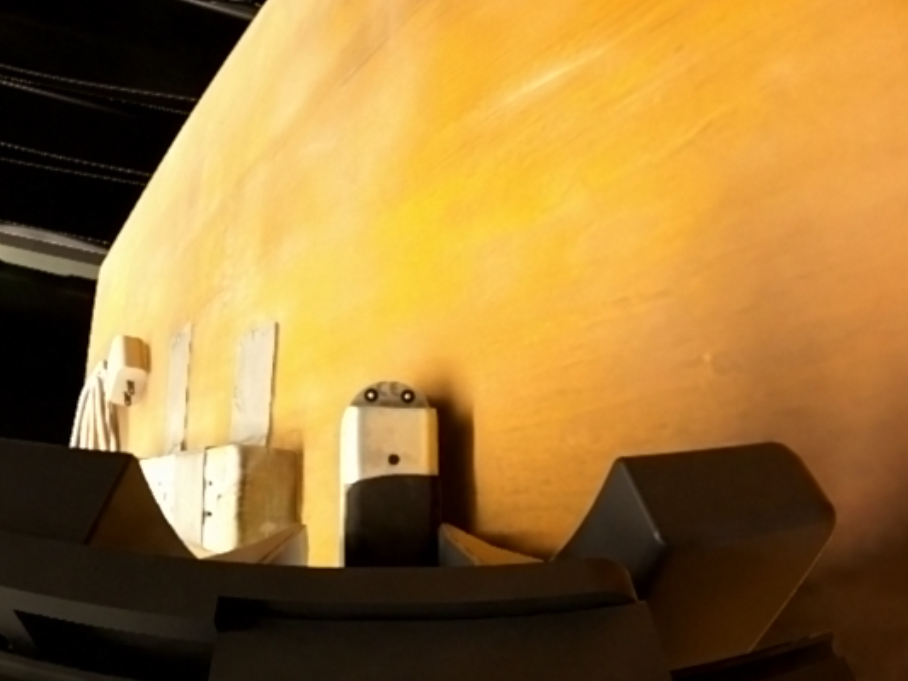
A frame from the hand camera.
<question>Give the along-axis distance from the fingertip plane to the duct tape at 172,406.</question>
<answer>21.4 cm.</answer>
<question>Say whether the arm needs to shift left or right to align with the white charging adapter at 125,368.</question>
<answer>Left.</answer>
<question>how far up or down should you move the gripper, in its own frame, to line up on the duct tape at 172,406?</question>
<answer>13.5 cm down.</answer>
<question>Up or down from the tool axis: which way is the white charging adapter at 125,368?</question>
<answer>Down.</answer>
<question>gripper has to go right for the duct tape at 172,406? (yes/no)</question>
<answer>No.</answer>
